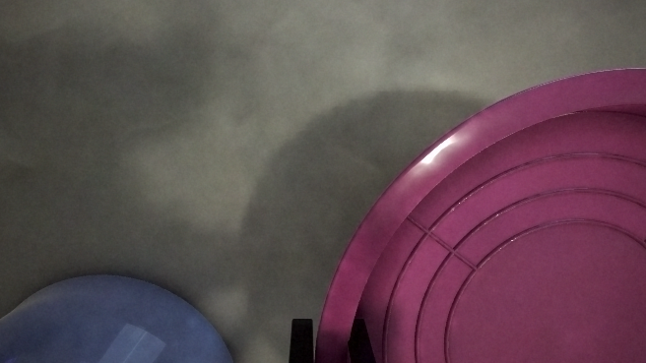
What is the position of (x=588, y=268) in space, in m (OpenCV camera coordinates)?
(0.091, 0.030, 0.119)

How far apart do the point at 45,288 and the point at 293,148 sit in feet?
0.522

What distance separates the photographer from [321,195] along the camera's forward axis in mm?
183

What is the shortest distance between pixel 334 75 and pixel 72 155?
14.6 centimetres

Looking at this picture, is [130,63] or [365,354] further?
[130,63]

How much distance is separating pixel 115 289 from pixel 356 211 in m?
0.135

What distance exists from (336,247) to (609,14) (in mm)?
183

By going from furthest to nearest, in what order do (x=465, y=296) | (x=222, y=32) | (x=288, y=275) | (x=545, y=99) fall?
(x=288, y=275), (x=222, y=32), (x=465, y=296), (x=545, y=99)

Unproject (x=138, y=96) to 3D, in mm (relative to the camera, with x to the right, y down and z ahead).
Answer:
(-97, -44, 172)

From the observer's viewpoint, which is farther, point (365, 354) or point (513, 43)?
point (513, 43)

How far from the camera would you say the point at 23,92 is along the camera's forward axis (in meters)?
0.169

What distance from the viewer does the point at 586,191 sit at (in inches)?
4.46

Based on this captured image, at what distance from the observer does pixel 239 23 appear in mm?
168

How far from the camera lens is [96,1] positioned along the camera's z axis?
164 millimetres

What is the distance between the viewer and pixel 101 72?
6.66 inches

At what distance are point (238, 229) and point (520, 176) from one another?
13.6 centimetres

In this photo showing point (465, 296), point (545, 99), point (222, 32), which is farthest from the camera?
point (222, 32)

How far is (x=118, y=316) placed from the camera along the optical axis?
6.23 inches

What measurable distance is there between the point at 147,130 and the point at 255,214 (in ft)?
0.238

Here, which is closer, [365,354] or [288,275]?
[365,354]

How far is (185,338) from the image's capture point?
17.0cm

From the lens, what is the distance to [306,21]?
0.169 m

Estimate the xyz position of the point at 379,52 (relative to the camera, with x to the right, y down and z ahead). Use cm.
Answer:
(2.9, -6.6, 17.3)
